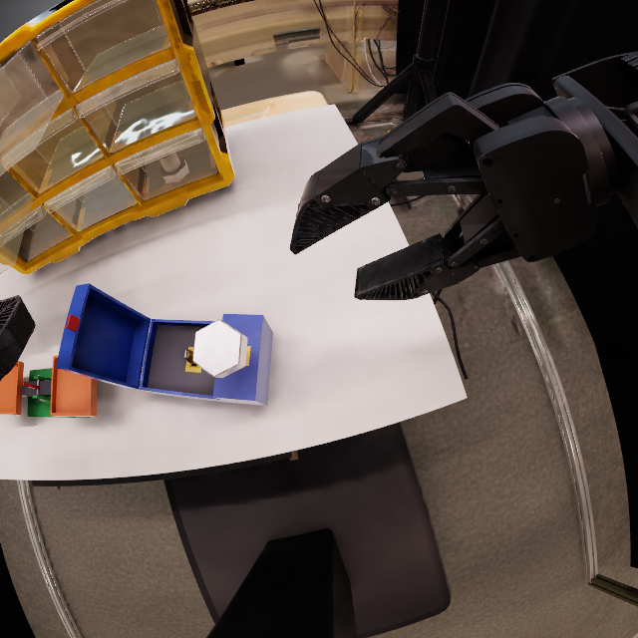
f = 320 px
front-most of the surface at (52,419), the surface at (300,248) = the surface at (300,248)
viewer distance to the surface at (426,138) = 4.5 inches
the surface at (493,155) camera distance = 3.8 inches
